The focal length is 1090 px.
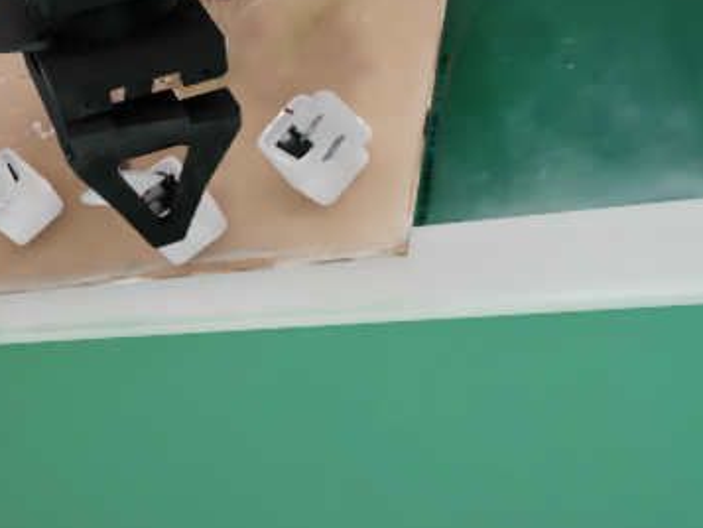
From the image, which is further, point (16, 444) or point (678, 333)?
point (16, 444)

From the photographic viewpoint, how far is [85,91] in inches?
15.07

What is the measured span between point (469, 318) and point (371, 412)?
5.5 centimetres

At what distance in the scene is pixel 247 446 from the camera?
1.488ft

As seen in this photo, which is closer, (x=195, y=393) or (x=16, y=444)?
(x=195, y=393)

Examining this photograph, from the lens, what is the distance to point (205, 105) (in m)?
0.418

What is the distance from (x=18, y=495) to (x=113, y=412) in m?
0.057

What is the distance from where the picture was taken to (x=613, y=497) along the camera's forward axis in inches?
14.76

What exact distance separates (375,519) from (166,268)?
16.5cm

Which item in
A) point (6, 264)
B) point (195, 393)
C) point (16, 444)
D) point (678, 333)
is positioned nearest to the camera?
point (678, 333)

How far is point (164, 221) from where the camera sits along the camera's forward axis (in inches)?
18.02

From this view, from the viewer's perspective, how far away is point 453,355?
431mm

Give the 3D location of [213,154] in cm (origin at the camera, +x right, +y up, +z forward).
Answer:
(-5.4, 4.3, 42.7)

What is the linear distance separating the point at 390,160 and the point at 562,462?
0.522 feet

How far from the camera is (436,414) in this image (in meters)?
0.422

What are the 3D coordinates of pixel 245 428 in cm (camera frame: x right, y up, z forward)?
(-4.5, -6.9, 45.8)

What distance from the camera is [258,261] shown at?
1.590ft
